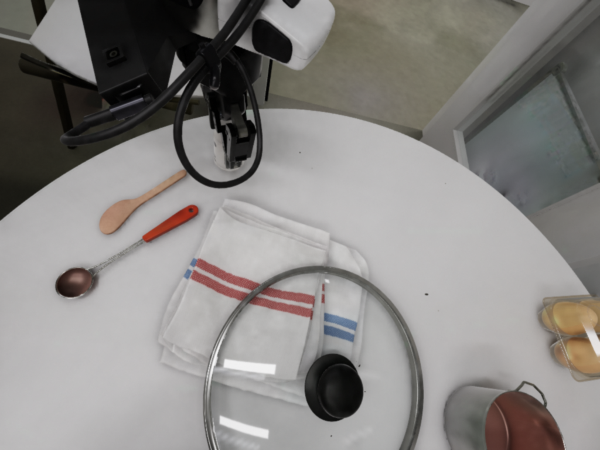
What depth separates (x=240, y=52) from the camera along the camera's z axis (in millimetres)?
236

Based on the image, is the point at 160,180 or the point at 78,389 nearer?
the point at 78,389

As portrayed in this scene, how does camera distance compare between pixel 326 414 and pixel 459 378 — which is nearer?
pixel 326 414

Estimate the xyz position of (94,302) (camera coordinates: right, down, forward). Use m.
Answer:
(-0.224, 0.085, 0.313)

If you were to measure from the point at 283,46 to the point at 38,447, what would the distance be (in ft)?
1.319

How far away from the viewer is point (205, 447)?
285 millimetres

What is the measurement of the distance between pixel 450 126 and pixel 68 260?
1412 millimetres

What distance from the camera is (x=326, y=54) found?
166.7 cm

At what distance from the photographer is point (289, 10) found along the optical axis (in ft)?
0.659

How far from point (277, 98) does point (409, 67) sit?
928 millimetres

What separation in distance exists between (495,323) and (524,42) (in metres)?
1.040

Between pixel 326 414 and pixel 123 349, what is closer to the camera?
pixel 326 414

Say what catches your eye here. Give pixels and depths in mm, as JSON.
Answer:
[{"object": "wooden spoon", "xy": [120, 216], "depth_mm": 350}]

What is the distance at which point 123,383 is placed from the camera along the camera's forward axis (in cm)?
29.1

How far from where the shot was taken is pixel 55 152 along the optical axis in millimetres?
1107

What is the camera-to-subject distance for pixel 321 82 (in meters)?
1.568

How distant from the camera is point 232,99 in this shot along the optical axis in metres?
0.273

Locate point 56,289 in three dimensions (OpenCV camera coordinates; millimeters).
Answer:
(-255, 67, 301)
